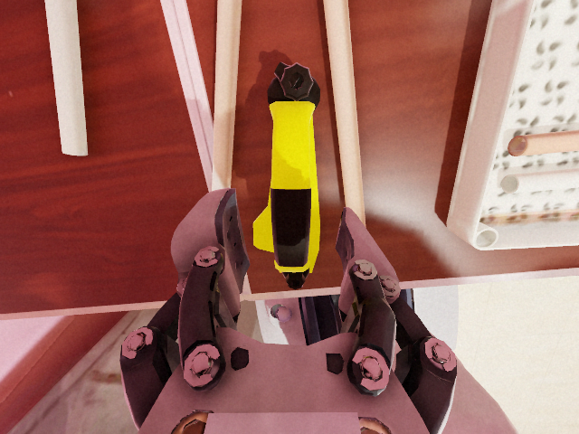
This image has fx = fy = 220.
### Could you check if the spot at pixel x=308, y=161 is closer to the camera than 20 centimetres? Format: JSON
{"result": true}

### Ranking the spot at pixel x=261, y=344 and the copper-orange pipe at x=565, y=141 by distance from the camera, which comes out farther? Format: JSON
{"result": "copper-orange pipe at x=565, y=141"}

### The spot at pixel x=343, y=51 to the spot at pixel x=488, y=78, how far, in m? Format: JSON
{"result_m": 0.103}

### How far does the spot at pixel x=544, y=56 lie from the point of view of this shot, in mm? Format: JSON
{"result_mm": 152}

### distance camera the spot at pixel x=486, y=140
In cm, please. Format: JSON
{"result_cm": 15.3}

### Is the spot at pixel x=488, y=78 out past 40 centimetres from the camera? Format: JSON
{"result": false}

